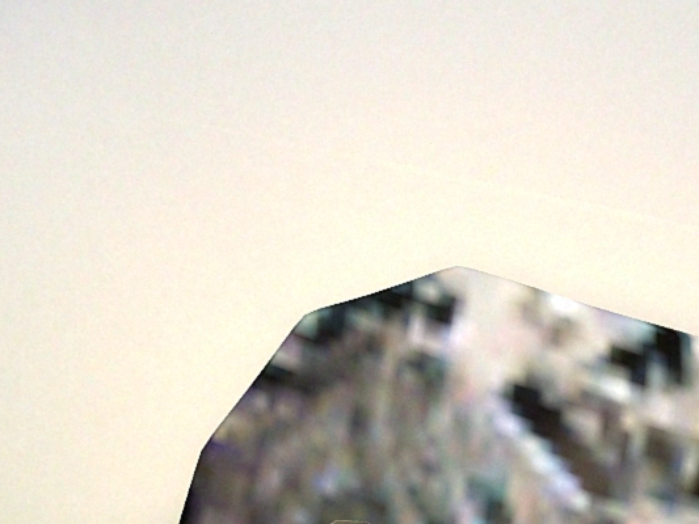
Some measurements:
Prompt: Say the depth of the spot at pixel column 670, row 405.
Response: About 139 mm.

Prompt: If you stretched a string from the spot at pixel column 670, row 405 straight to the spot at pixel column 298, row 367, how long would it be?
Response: About 54 mm.

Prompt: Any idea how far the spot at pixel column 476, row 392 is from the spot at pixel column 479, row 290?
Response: About 17 mm.

